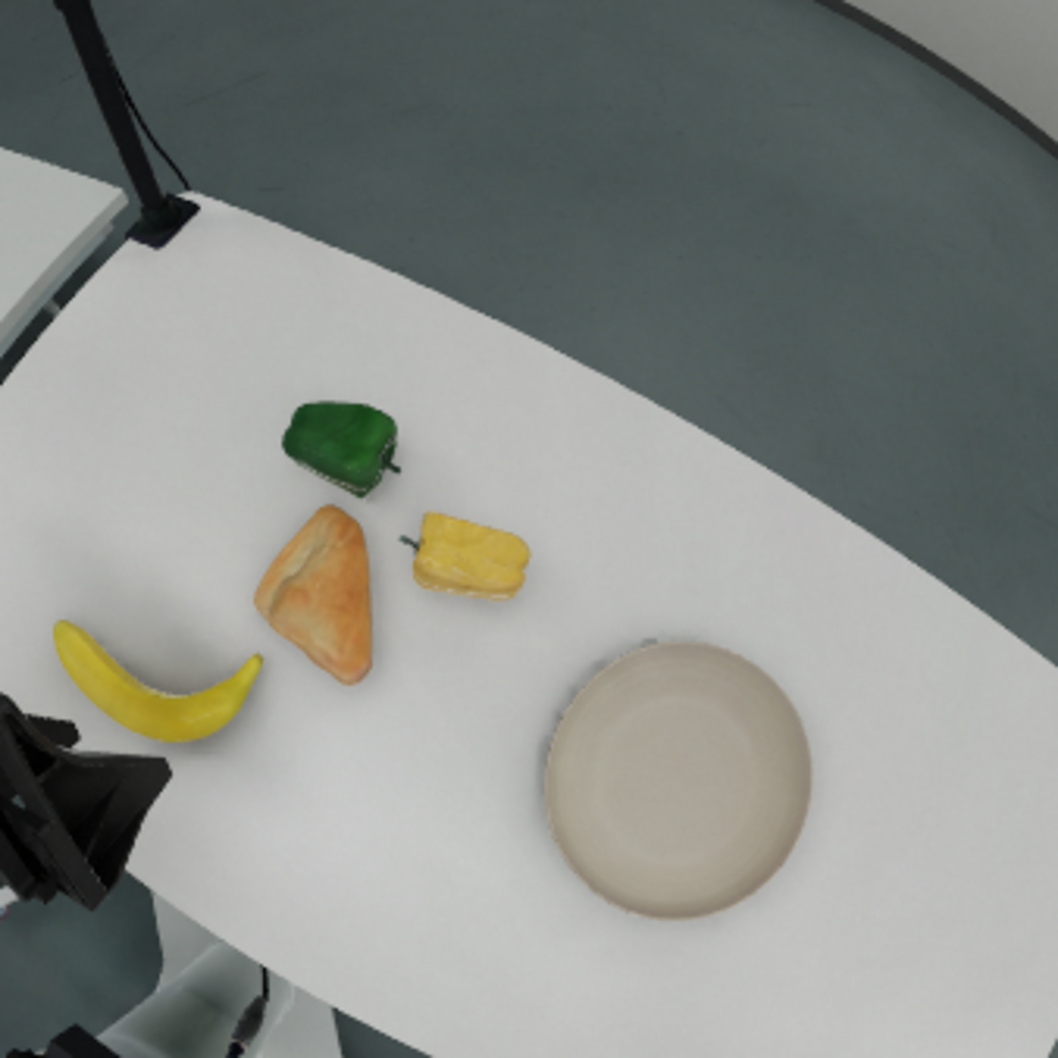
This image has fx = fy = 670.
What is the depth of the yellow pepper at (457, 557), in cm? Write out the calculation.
Physical size ~ 10.0 cm
Opposite edges: (397, 541), (525, 576)
Apparent size = sqrt((525 - 397)**2 + (576 - 541)**2) = 133 px
Distance from the camera = focal length * physical size / apparent size = 670 * 10.0 / 133 = 50.4 cm
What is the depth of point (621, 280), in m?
1.65
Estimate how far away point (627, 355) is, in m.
1.58
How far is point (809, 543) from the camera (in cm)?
59.0
